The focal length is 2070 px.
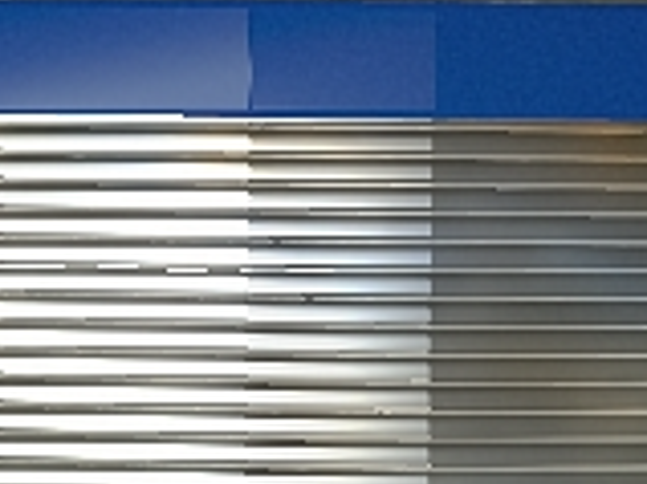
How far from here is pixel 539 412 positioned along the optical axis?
0.139 metres

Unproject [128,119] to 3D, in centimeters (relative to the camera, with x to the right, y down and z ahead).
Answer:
(-1.3, -0.8, 13.5)

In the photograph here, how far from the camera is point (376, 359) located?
0.449ft

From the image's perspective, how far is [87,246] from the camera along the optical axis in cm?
13.6

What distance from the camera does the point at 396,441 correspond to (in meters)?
0.137

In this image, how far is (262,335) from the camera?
136mm

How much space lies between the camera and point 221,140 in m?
0.135

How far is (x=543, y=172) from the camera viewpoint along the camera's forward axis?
138 millimetres

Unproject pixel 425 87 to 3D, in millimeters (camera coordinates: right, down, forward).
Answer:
(7, -10, 135)

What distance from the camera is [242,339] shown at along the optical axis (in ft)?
0.446

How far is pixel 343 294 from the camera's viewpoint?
0.448 ft
